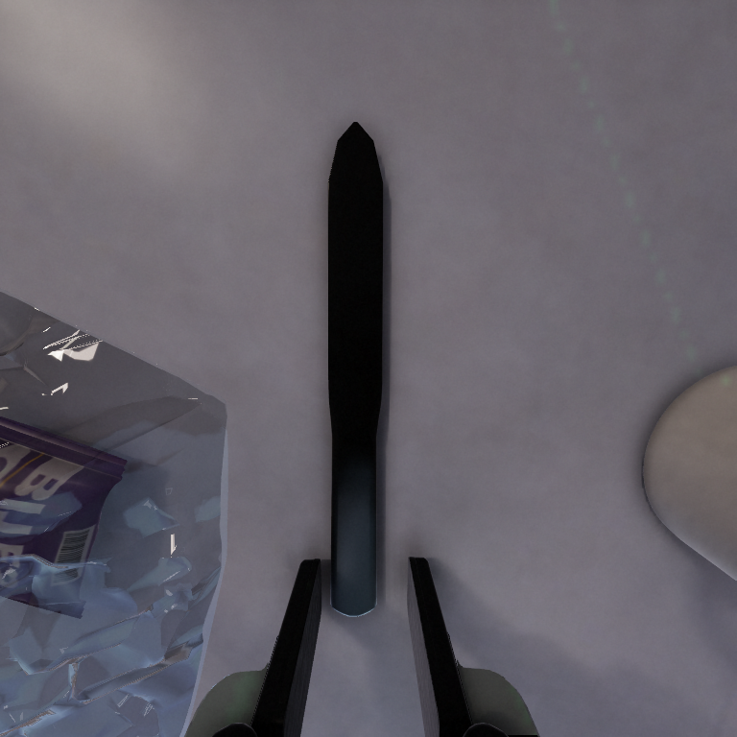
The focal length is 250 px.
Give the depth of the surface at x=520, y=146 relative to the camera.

73 millimetres

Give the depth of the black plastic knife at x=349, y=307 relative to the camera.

76 millimetres

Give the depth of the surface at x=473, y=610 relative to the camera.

92 millimetres

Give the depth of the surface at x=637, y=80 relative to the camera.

71 millimetres

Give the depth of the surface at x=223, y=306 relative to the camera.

79 millimetres

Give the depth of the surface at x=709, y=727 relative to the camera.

99 millimetres

